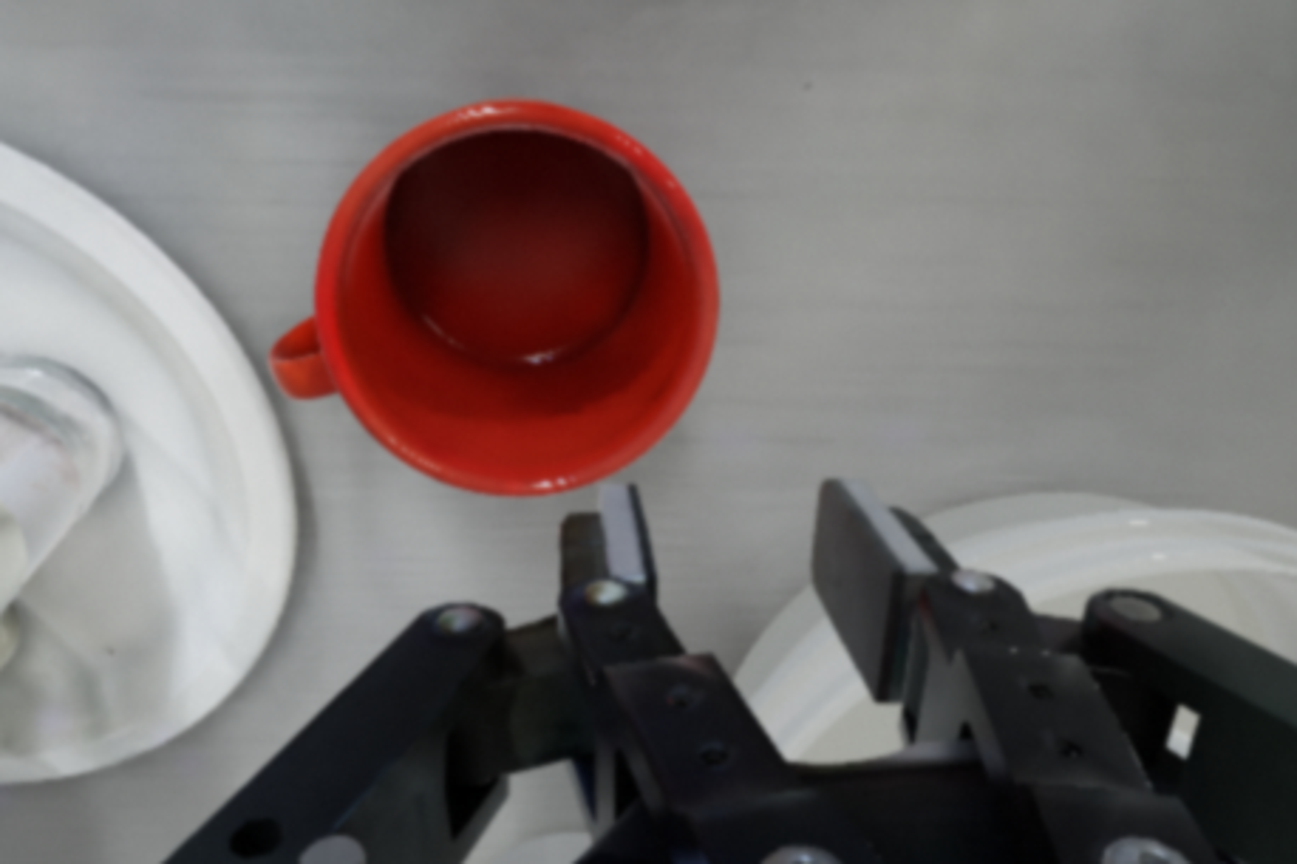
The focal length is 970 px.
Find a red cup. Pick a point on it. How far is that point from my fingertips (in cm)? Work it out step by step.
Where the fingertips would meet: pixel (724, 530), depth ≈ 17.1 cm
Red cup: pixel (499, 262), depth ≈ 29.1 cm
Ahead = object depth − fingertip depth = 29.1 − 17.1 = 12.0 cm
Right of the fingertips ≈ -4.9 cm
Down from the fingertips ≈ -7.5 cm
Distance = √(ahead² + right² + down²) = √(12.0² + (-4.9)² + (-7.5)²) = 15.0 cm
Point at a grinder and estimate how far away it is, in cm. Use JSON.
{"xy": [9, 420], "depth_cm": 26.0}
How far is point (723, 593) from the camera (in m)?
0.352
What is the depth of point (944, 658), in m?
0.112
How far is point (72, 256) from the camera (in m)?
0.272
